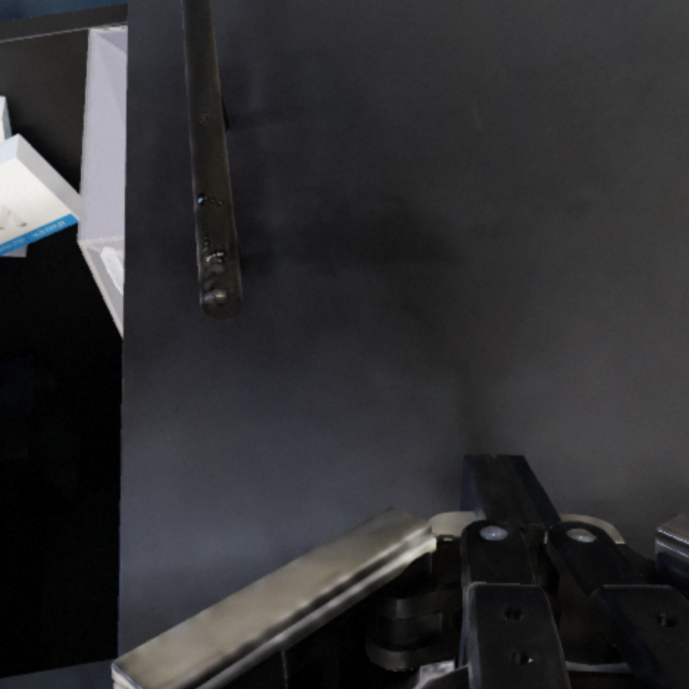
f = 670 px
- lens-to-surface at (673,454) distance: 0.183 meters
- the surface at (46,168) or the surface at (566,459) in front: the surface at (566,459)
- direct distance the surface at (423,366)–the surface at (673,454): 0.073 meters
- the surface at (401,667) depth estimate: 0.114 meters
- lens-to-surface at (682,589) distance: 0.110 meters
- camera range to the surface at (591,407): 0.192 meters
